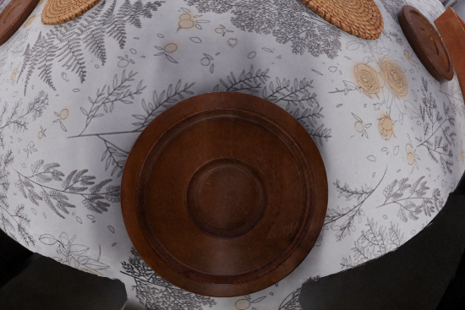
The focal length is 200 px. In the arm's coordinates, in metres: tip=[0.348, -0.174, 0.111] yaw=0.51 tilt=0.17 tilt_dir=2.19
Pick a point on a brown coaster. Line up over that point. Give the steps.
Brown coaster: at (413, 42)
Where the gripper would land: (213, 272)
Offset right in the picture ≈ 0.219 m
Offset up in the picture ≈ 0.179 m
Picture right, in the arm's axes = (cos(yaw), sin(yaw)) = (cos(0.51), sin(0.51)) = (0.873, 0.488)
Picture up, in the arm's axes = (-sin(yaw), cos(yaw)) = (-0.488, 0.873)
Move = offset right × picture right + offset up × picture up = 0.219 × (0.873, 0.488) + 0.179 × (-0.488, 0.873) = (0.104, 0.263) m
Target = tip + move = (0.348, -0.174) + (0.104, 0.263) = (0.452, 0.089) m
Distance to move = √(0.104² + 0.263²) = 0.283 m
Already lined up (within 0.02 m)? 0.283 ≥ 0.02, so no
